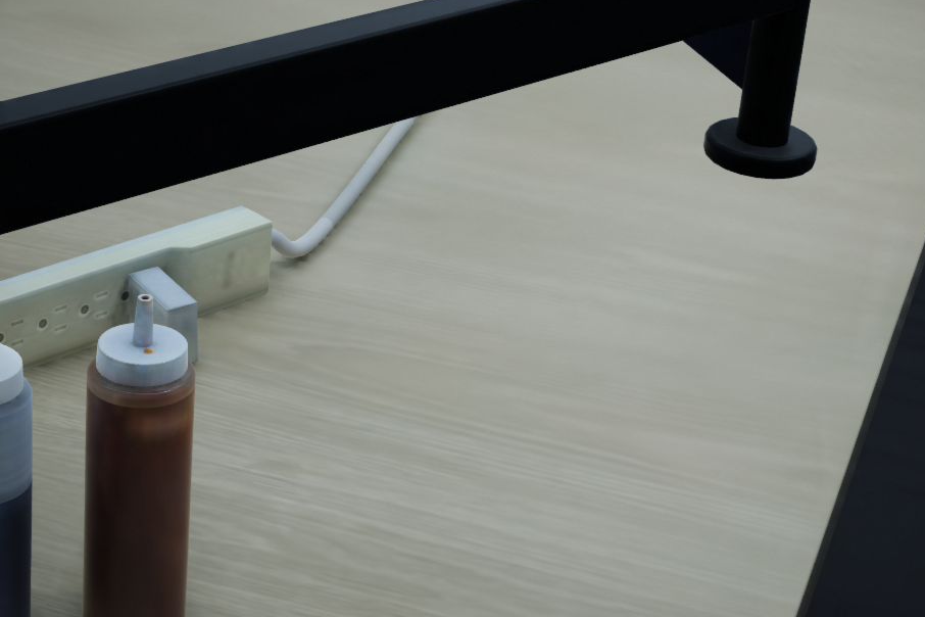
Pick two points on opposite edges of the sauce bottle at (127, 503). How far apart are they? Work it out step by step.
Real size ≈ 4.7 cm
Edge pixels: (84, 502), (189, 506)
Size in the image = √((189 − 84)² + (506 − 502)²) = 105 px
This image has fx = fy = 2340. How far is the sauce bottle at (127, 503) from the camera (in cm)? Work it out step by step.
Distance = focal length × real size / size in the image = 2340 × 4.7 / 105 = 104.7 cm
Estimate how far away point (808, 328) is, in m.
1.46
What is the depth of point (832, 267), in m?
1.55
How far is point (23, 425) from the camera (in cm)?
102.1
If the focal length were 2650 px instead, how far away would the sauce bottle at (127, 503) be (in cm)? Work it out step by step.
Distance = focal length × real size / size in the image = 2650 × 4.7 / 105 = 118.6 cm
